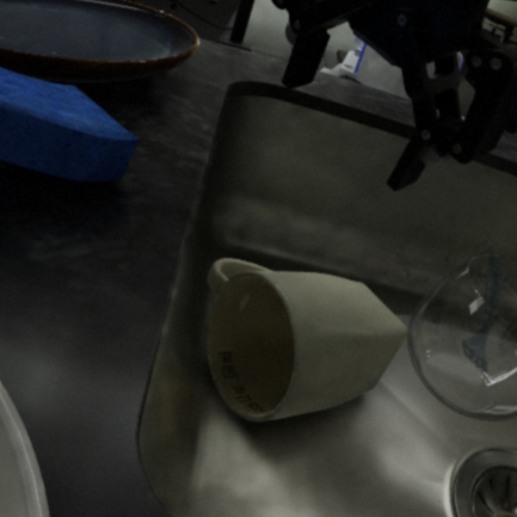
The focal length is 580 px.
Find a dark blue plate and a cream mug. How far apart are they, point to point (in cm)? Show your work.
Dark blue plate: pixel (129, 51), depth ≈ 39.9 cm
Cream mug: pixel (256, 315), depth ≈ 39.6 cm
Difference in the image plane ≈ 21.1 cm
Depth difference = 39.9 - 39.6 = 0.3 cm
Distance = √(difference in the image plane² + depth difference²) = √(21.1² + 0.3²) = 21.1 cm
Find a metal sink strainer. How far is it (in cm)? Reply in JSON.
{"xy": [499, 500], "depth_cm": 38.0}
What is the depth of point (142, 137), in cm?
31.8
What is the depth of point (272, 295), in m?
0.391
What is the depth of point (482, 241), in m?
0.541
